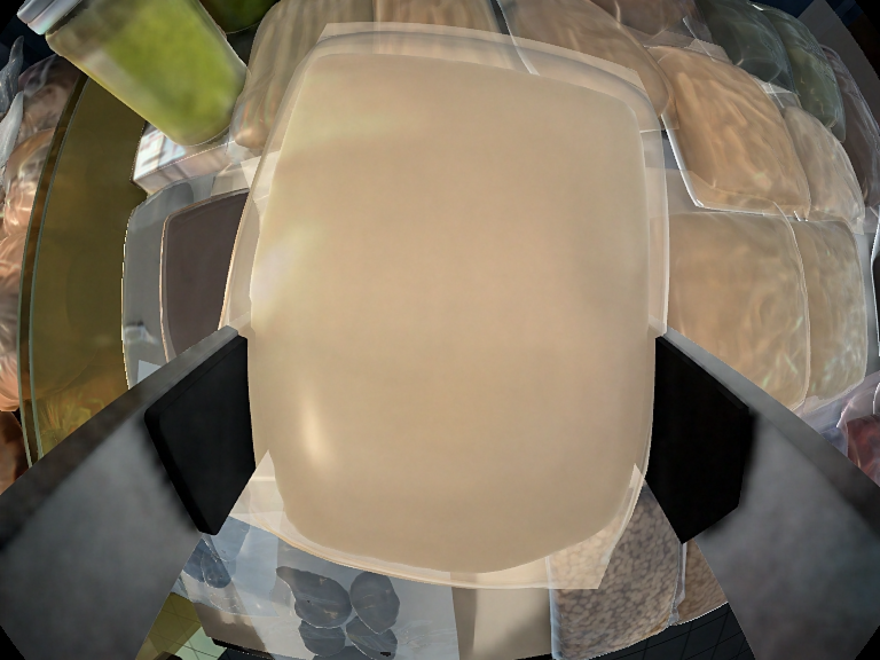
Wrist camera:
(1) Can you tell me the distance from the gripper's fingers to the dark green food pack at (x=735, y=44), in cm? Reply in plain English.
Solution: The dark green food pack at (x=735, y=44) is 30.7 cm away.
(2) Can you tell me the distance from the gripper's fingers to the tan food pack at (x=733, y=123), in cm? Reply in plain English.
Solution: The tan food pack at (x=733, y=123) is 21.8 cm away.
